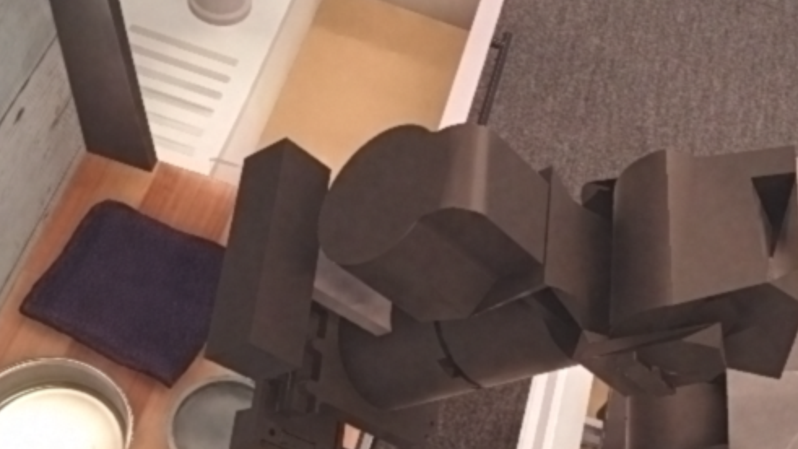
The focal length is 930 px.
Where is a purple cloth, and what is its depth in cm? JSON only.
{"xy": [164, 298], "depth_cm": 61.1}
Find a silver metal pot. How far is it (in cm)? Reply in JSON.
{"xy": [65, 425], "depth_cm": 57.0}
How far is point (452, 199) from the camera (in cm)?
29.9
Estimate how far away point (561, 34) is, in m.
1.54
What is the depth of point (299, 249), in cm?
35.8
